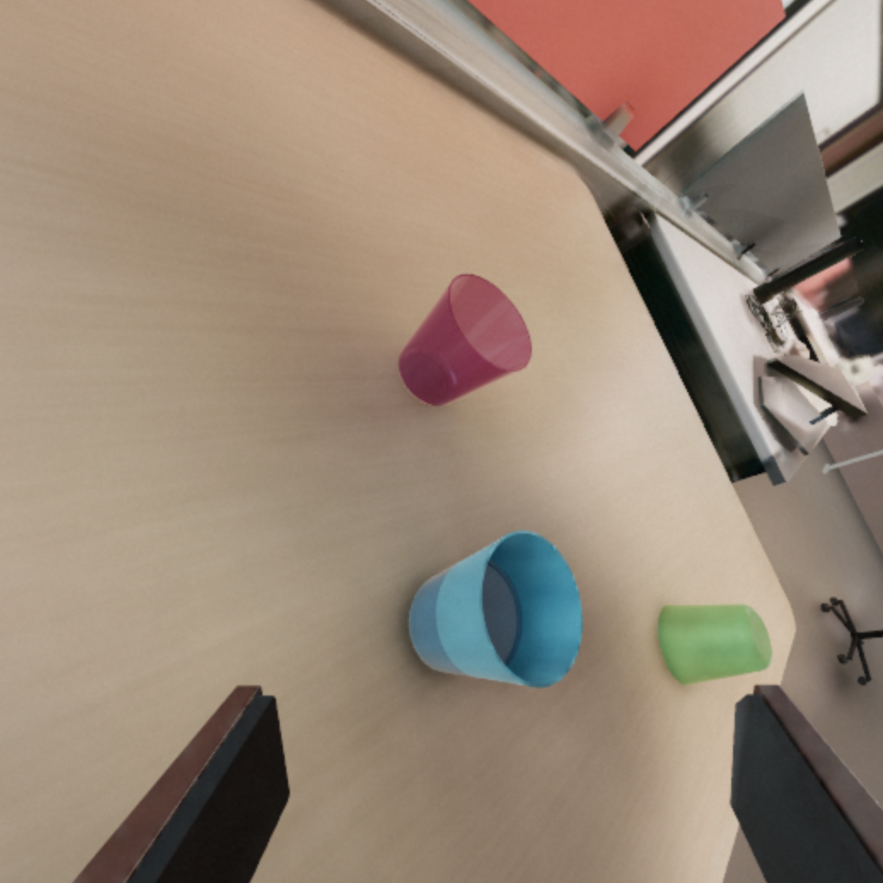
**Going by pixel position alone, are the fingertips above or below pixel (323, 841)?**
above

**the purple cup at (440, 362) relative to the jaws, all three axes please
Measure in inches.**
left 1.8 inches; up 1.9 inches; forward 9.4 inches

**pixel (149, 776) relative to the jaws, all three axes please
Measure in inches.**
left 5.5 inches; down 3.8 inches; forward 2.8 inches

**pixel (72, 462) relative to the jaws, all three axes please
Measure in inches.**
left 7.4 inches; up 0.6 inches; forward 4.7 inches

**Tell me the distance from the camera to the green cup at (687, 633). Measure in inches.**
around 16.8 inches

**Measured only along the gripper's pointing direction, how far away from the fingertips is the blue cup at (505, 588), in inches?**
around 7.3 inches

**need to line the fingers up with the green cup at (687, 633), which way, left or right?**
right

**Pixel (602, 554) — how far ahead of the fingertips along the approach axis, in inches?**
around 13.0 inches

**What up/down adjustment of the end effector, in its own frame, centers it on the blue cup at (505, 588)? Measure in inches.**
down 3.5 inches

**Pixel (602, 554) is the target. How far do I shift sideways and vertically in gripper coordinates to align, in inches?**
right 3.6 inches; down 5.7 inches

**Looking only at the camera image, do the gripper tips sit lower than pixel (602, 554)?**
yes

